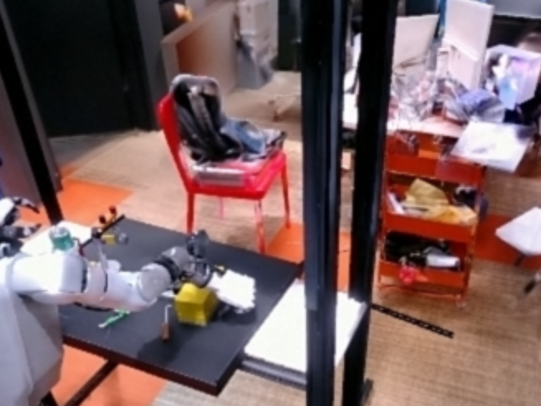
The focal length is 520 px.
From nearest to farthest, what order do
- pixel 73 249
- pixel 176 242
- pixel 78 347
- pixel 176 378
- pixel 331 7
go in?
1. pixel 331 7
2. pixel 176 378
3. pixel 78 347
4. pixel 73 249
5. pixel 176 242

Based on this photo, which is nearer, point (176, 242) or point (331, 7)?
point (331, 7)

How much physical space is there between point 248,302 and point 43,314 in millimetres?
470

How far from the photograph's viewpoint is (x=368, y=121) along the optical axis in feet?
3.686

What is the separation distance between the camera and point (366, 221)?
124.2 centimetres

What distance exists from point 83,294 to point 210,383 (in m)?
0.400

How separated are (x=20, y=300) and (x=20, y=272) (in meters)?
0.048

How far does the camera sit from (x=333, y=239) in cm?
95.7

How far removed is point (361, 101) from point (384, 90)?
5.7 cm

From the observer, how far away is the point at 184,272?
1168 millimetres

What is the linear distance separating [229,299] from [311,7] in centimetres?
70.5

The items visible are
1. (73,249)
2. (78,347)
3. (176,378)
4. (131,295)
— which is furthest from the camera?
(73,249)

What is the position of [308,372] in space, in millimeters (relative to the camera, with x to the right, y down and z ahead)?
(88, 390, 1171)

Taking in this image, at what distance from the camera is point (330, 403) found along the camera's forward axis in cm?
119.9

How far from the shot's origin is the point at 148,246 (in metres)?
1.632

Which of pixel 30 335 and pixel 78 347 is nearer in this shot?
pixel 30 335

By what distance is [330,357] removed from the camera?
1.114 m

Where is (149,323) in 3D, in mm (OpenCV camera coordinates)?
(-297, 306, 1336)

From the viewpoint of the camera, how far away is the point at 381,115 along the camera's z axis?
3.621 feet

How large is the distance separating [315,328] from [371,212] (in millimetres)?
321

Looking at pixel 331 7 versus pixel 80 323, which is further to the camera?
pixel 80 323

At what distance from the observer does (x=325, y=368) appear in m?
1.155

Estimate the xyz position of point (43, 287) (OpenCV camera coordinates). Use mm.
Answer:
(-349, 136, 863)
